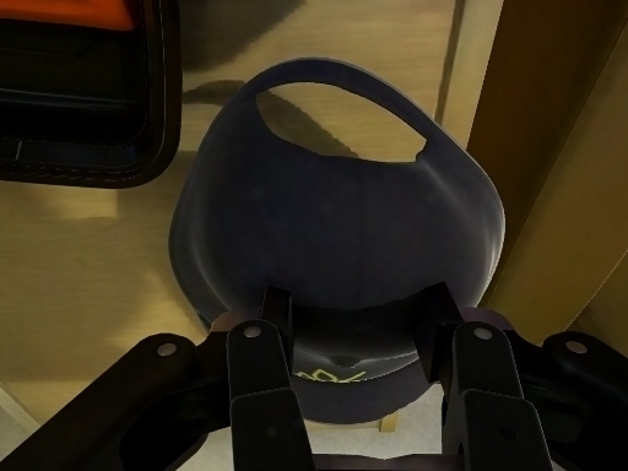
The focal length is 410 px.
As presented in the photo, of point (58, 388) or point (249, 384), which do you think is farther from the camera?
point (58, 388)

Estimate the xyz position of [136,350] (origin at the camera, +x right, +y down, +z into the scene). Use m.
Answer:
(-0.038, 0.024, 0.087)

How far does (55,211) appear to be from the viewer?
25.1 cm

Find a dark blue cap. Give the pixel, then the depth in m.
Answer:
(355, 353), 0.135 m

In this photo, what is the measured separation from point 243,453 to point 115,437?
0.027 meters

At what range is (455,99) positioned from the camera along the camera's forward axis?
20.7cm

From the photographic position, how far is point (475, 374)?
0.265 feet

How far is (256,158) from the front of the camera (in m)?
0.114

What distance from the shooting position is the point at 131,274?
0.289 meters

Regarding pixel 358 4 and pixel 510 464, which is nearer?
pixel 510 464

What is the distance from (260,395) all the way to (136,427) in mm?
36

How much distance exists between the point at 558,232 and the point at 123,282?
0.337m

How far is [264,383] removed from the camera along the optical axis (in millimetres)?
79

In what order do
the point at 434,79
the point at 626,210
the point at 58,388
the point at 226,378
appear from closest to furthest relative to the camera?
the point at 226,378
the point at 434,79
the point at 626,210
the point at 58,388

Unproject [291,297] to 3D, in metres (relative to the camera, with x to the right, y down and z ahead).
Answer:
(-0.006, 0.017, 0.114)

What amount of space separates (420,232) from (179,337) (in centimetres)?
6.5

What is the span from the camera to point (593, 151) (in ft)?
0.916

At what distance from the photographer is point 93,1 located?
0.492 feet
